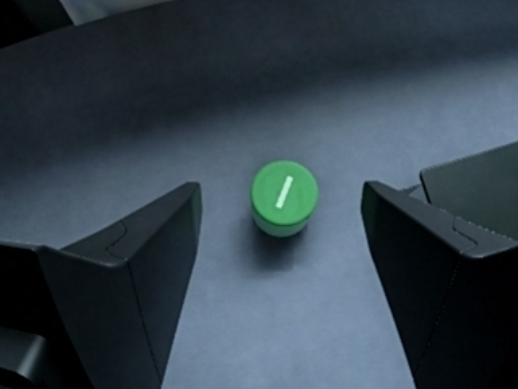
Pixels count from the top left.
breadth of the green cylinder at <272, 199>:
2.8 centimetres.
